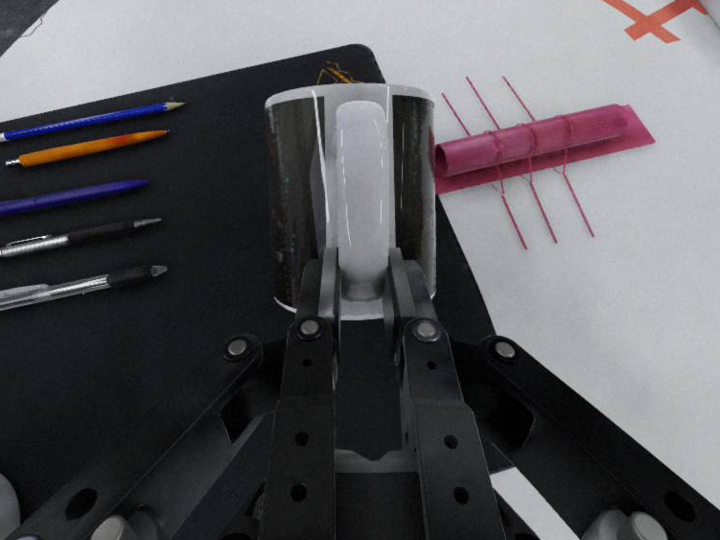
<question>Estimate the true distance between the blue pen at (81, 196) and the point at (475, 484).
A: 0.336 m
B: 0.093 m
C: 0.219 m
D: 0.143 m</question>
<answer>A</answer>
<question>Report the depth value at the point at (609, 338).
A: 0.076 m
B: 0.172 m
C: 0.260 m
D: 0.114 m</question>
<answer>C</answer>
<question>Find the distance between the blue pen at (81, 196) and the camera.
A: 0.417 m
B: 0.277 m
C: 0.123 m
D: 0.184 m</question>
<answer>B</answer>
